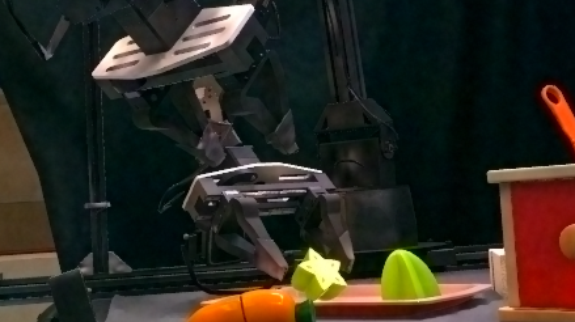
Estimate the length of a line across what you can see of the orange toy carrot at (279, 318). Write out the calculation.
Physical size ≈ 4.5 cm
Endpoints: (246, 318), (315, 318)
Apparent size = 315 - 246 = 69 px
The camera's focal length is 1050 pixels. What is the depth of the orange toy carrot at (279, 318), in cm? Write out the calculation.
Distance = focal length * physical size / apparent size = 1050 * 4.5 / 69 = 68.5 cm
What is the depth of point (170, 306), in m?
1.011
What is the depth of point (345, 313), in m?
0.820
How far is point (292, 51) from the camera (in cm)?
153.2
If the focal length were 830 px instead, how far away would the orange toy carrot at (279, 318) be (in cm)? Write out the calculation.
Distance = focal length * physical size / apparent size = 830 * 4.5 / 69 = 54.1 cm
